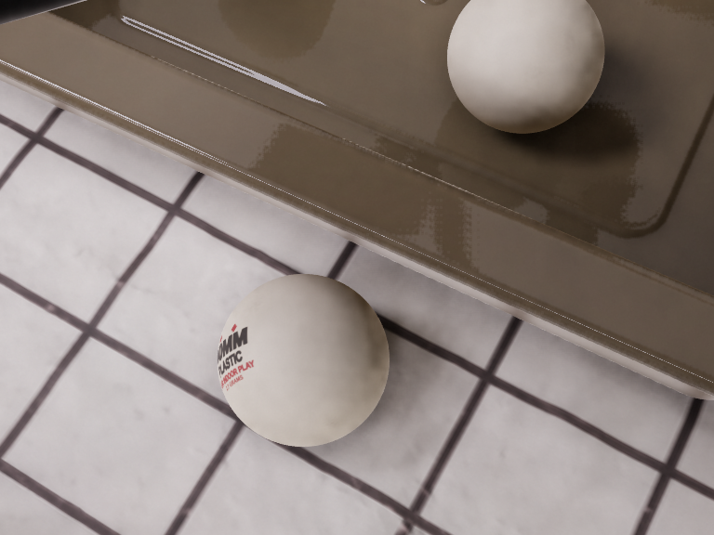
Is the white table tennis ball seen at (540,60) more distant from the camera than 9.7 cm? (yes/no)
Yes.
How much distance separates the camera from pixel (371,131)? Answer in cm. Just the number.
26.5
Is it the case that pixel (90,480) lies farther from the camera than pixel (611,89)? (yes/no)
No.
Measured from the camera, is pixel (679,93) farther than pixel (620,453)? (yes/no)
Yes.
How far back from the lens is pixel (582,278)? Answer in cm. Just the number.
15.0
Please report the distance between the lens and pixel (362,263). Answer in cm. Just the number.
25.2
